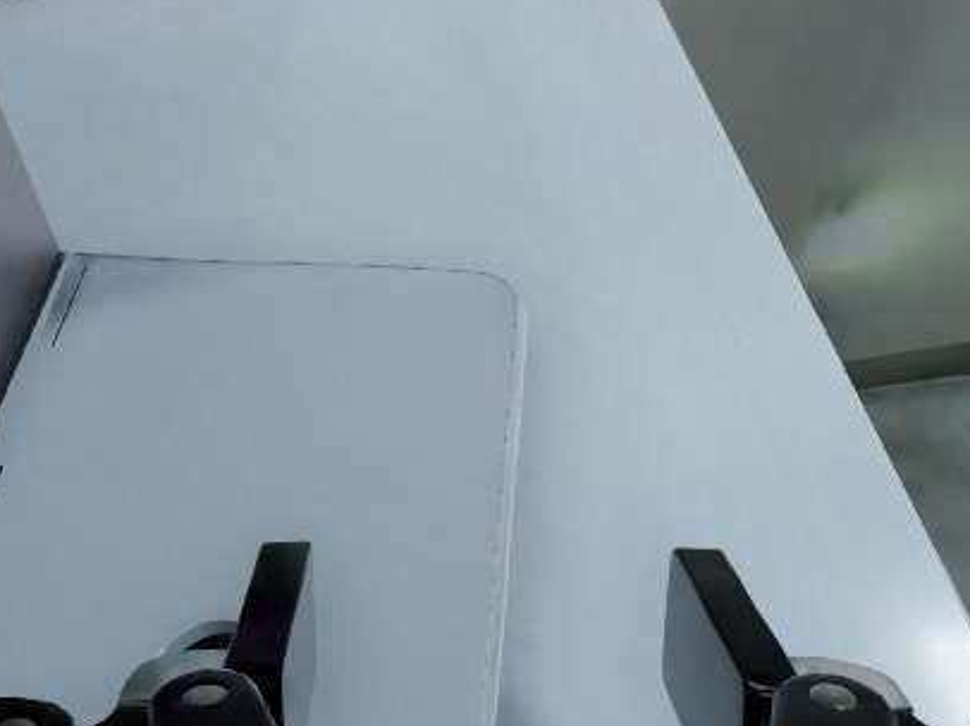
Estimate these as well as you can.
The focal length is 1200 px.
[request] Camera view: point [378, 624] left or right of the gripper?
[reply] Left
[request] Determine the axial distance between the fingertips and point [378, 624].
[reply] 1.6 centimeters
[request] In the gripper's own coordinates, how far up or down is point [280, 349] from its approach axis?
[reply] 1.9 centimeters up
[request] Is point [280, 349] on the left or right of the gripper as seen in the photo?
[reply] Left
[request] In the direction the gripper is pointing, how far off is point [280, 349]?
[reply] 6.4 centimeters
